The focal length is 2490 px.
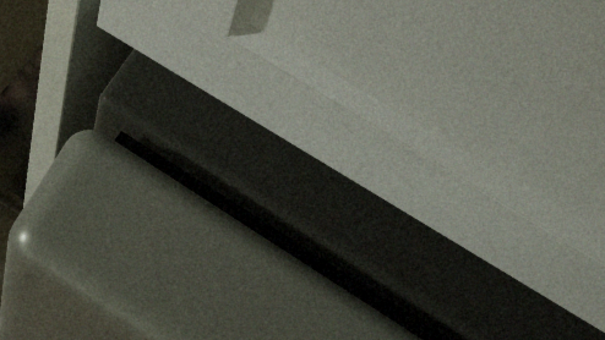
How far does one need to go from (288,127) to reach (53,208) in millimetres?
102

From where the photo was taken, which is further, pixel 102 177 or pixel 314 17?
pixel 102 177

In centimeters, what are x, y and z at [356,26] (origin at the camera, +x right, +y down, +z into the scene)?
(2.0, -5.3, 91.1)

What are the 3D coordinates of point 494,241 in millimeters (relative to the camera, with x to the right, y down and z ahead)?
(75, 28, 977)

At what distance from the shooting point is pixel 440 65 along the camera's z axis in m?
0.902

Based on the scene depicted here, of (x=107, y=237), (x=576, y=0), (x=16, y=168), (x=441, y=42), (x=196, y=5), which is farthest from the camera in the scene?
(x=16, y=168)

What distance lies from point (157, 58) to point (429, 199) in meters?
0.125

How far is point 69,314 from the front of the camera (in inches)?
40.47

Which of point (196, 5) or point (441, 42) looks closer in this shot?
point (441, 42)

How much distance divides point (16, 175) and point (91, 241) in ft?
2.977

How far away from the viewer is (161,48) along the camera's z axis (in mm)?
995

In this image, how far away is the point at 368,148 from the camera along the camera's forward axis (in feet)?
3.180

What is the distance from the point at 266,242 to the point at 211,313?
1.55 inches

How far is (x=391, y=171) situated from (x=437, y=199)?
0.070 feet

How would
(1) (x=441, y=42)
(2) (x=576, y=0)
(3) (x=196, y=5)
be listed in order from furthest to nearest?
1. (3) (x=196, y=5)
2. (1) (x=441, y=42)
3. (2) (x=576, y=0)

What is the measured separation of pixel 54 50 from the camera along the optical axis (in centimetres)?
110.6

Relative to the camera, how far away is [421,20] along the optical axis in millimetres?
882

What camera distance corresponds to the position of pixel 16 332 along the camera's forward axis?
108.7 centimetres

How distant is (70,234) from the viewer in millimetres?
1006

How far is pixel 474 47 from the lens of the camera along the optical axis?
878 mm

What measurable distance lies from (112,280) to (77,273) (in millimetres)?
14

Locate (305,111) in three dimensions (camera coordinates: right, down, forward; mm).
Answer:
(1, -23, 972)

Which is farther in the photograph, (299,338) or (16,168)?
(16,168)
